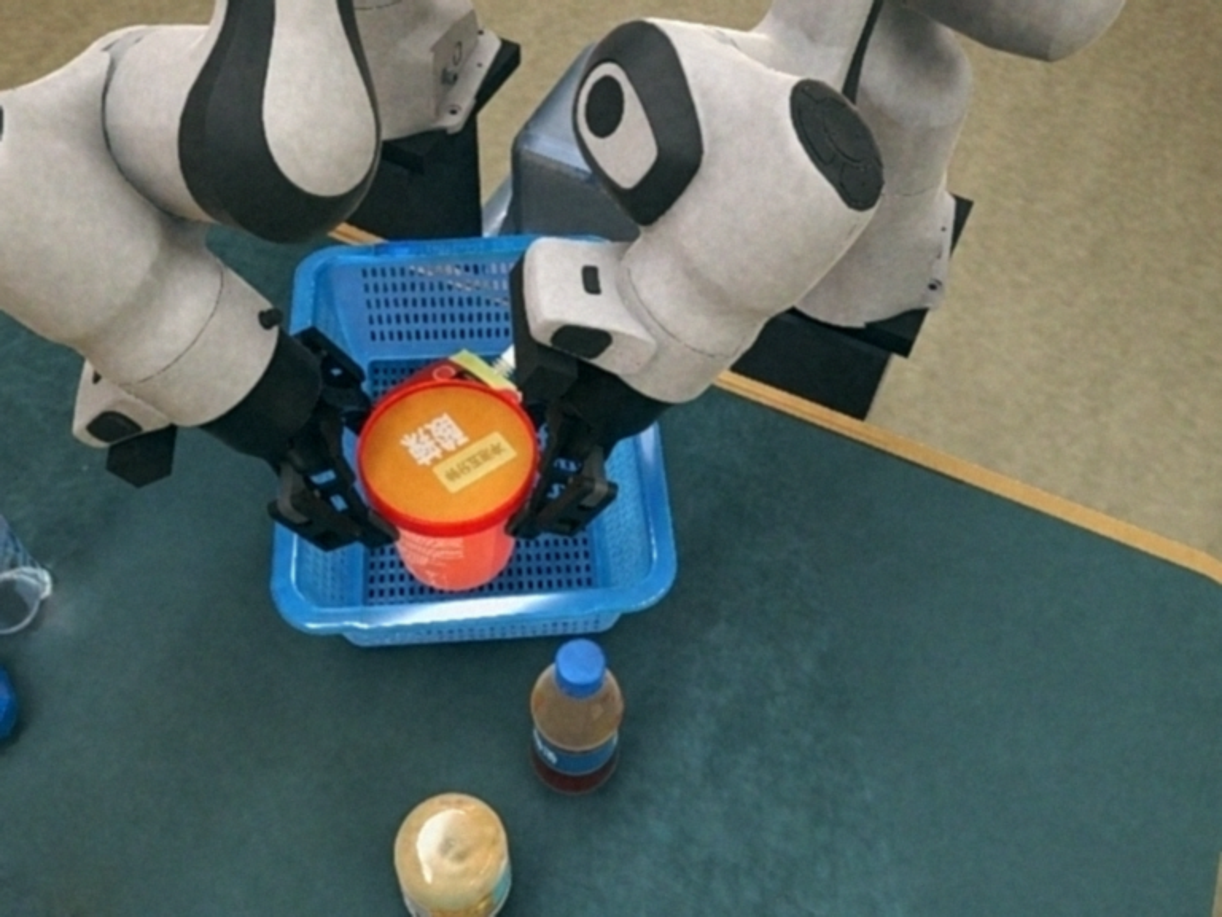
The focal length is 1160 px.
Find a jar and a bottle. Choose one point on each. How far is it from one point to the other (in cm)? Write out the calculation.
Jar: at (471, 871), depth ≈ 67.2 cm
Bottle: at (587, 733), depth ≈ 70.5 cm
Difference across the image ≈ 9.9 cm
Depth difference = 70.5 - 67.2 = 3.3 cm
Distance = sqrt(difference across the image^2 + depth difference^2) = sqrt(9.9^2 + 3.3^2) = 10.4 cm
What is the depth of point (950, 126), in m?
0.89
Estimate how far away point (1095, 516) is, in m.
0.96
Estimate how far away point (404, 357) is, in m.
1.00
